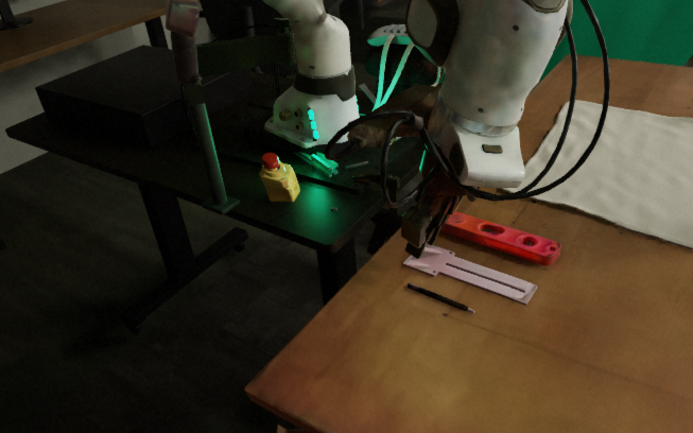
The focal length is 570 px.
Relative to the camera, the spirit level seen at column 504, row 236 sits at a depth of 0.8m.
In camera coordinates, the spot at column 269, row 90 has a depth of 1.6m.
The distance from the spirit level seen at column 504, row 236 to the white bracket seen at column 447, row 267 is 0.1m.
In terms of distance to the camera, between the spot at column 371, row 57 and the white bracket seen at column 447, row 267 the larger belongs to the spot at column 371, row 57.
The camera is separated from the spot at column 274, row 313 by 2.0m.
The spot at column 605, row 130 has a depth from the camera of 1.1m.
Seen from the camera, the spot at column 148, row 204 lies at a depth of 1.8m.
